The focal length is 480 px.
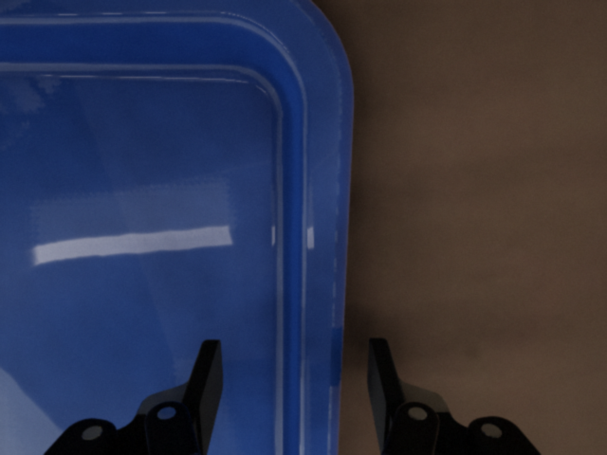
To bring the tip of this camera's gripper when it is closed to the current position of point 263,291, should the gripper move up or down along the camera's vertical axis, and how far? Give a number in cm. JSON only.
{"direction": "up", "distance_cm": 2.3}

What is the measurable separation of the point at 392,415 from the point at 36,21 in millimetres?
162

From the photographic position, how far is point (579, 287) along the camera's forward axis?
16.3 cm

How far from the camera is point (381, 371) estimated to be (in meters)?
0.154

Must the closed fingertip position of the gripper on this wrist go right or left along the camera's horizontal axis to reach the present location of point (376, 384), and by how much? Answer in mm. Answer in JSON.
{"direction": "right", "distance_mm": 27}

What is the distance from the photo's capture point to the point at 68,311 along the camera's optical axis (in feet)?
0.704

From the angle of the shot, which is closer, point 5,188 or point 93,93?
point 93,93

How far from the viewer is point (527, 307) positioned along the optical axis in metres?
0.169

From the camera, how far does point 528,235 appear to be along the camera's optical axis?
0.531 ft

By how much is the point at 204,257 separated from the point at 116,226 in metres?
0.039

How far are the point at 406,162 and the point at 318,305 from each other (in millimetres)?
57

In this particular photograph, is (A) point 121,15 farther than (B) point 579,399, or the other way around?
(B) point 579,399

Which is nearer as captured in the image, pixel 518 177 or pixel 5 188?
pixel 518 177

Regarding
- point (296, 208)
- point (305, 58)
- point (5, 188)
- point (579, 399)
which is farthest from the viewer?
point (5, 188)

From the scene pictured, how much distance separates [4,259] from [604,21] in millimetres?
244

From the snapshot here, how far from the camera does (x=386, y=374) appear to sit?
6.00 inches

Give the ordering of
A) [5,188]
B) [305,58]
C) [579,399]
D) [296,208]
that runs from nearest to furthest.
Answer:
1. [305,58]
2. [296,208]
3. [579,399]
4. [5,188]

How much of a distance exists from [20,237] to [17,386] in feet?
0.267

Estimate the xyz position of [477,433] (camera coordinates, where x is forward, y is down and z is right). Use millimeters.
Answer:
(125, 54, 45)

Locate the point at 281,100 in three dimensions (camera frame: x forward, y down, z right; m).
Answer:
(0.162, -0.043, -0.007)

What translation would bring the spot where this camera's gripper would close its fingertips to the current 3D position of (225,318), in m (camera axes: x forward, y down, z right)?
(0.014, -0.011, -0.029)

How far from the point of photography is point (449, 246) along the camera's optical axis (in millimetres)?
169

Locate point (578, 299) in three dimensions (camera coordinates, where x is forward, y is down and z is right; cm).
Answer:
(16.4, 2.4, 9.4)

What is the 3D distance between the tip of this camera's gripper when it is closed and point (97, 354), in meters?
0.098

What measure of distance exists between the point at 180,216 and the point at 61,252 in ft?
0.201

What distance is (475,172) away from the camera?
0.524ft

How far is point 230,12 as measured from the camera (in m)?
0.134
